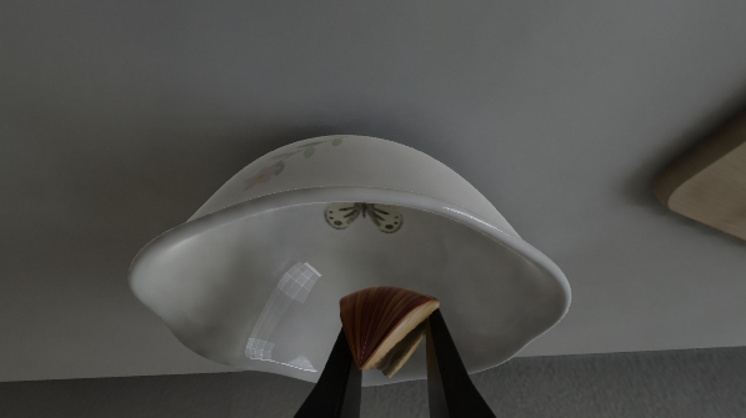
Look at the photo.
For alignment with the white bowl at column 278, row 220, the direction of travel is left.
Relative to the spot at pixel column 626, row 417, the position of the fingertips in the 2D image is higher.
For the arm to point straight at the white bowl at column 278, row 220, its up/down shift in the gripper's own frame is 16 mm up.
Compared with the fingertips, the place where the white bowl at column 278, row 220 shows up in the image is higher.
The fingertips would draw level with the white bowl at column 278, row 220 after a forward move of 37 mm.
